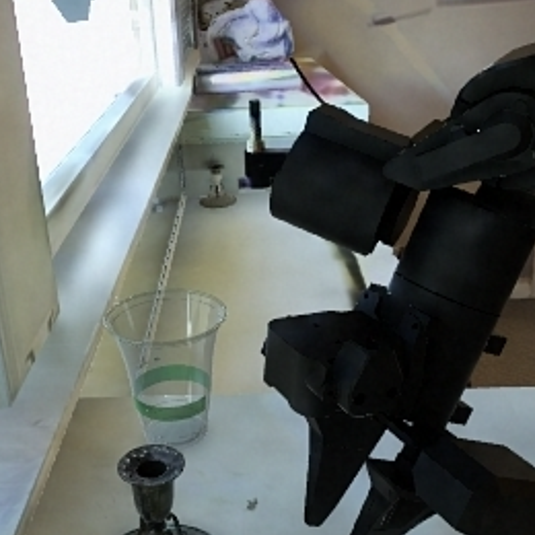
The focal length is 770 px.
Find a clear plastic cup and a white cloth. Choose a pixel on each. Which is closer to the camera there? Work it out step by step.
Clear plastic cup: at (182, 394), depth ≈ 58.9 cm
White cloth: at (266, 40), depth ≈ 206.1 cm
Compare the depths: 58.9 < 206.1
Closer to the camera: clear plastic cup
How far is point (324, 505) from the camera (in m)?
0.442
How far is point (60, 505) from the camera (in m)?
0.565
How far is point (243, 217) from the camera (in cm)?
177.5
